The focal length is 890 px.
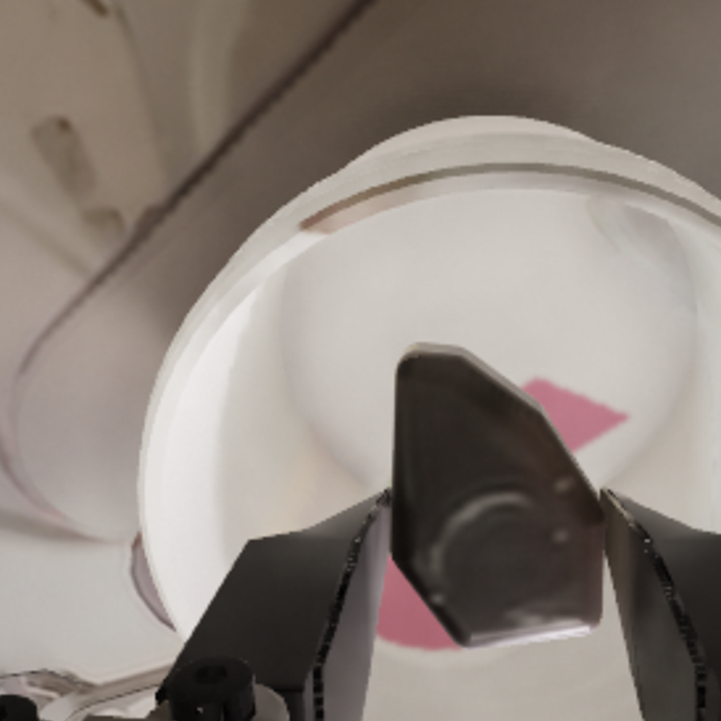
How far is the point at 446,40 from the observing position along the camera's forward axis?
16.1 centimetres

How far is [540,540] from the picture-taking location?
0.116 meters

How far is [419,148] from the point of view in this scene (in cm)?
11.3

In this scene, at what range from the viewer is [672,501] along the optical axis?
0.166 m

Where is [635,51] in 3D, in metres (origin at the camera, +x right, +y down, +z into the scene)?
(0.051, -0.057, 0.157)

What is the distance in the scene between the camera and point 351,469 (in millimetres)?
193

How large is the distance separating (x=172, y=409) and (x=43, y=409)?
0.094 metres

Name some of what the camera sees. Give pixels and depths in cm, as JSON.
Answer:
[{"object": "dark grey angular block", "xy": [535, 543], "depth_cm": 11.6}]

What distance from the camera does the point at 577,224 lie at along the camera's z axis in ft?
0.550

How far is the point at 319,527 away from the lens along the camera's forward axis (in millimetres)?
99

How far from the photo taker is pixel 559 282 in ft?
0.566

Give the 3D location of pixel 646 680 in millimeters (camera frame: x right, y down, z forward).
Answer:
(30, 33, 90)

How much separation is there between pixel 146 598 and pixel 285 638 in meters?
0.150
